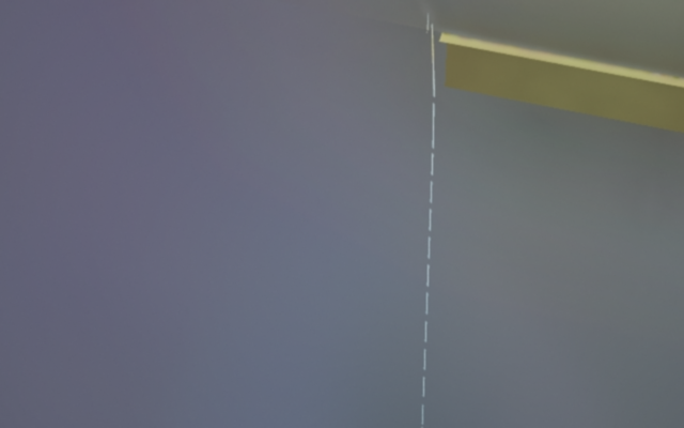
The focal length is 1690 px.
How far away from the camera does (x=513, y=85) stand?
0.685 m

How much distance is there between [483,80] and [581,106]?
0.041 metres

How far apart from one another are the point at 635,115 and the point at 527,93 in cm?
4.4

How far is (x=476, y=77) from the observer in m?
0.688

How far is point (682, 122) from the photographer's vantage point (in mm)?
671

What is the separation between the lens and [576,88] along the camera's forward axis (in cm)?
67.6

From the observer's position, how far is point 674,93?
66.2cm

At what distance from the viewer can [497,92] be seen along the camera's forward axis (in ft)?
2.263

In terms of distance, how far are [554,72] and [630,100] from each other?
32 mm

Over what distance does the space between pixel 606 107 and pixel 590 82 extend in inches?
0.52

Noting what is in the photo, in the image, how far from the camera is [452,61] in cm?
68.6

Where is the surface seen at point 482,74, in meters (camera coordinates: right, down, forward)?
(0.057, -0.057, 0.686)

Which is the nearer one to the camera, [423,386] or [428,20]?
[428,20]

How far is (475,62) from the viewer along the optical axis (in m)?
0.683

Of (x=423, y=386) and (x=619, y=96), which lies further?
(x=423, y=386)

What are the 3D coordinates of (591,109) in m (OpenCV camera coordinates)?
(0.101, -0.042, 0.681)

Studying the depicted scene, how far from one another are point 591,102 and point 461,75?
0.054m

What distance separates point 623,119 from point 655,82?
24 mm

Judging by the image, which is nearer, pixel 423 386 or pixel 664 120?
pixel 664 120

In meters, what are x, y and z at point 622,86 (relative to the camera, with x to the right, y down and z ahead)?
(0.111, -0.051, 0.668)

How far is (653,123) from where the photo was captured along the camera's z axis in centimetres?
67.6
